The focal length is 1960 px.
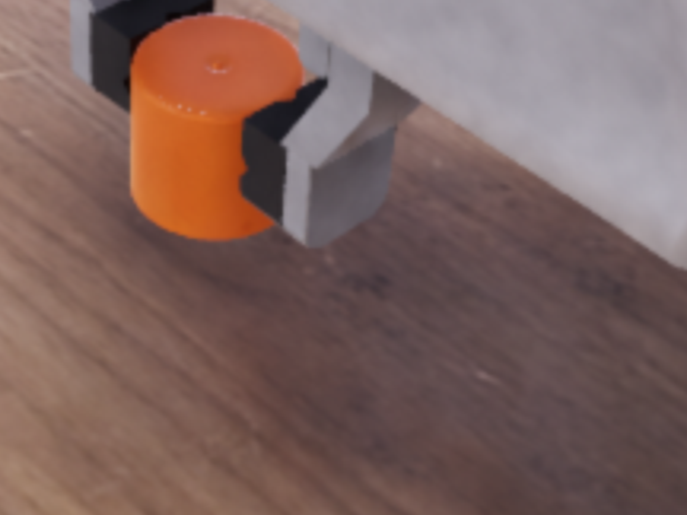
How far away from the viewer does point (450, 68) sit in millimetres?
232

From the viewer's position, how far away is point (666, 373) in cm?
33.5

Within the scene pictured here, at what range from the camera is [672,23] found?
0.669 feet

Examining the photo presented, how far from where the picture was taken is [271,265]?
0.346 m

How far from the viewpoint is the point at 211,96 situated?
11.44 inches

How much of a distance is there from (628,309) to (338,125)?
0.316ft

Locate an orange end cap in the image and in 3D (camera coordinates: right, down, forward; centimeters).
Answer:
(186, 189), at (-2.4, -1.0, 29.7)

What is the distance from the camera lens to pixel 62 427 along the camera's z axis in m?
0.314

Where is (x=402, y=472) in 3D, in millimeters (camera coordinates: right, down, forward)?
(9, 34, 313)

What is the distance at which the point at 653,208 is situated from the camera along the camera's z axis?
21.8cm

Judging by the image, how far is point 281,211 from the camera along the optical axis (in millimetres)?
289

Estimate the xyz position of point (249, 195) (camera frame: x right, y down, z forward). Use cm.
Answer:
(-1.4, -0.9, 29.3)

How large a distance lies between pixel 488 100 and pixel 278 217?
0.220 ft

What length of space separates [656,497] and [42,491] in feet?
0.317
